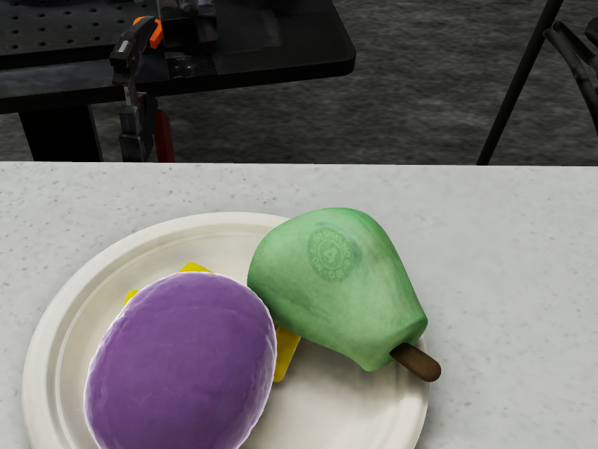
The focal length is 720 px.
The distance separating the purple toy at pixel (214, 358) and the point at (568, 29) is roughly 114.2 centimeters.
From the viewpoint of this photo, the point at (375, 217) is 40.5 centimeters away.
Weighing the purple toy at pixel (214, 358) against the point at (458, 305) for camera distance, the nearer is the purple toy at pixel (214, 358).
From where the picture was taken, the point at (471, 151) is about 171.8 centimeters away.
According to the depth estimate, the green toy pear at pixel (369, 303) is 29.4 centimeters from the camera.
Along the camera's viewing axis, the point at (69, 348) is 32.8 centimeters out.
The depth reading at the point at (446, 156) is 170.3 centimeters.
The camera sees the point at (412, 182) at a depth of 42.4 centimeters.
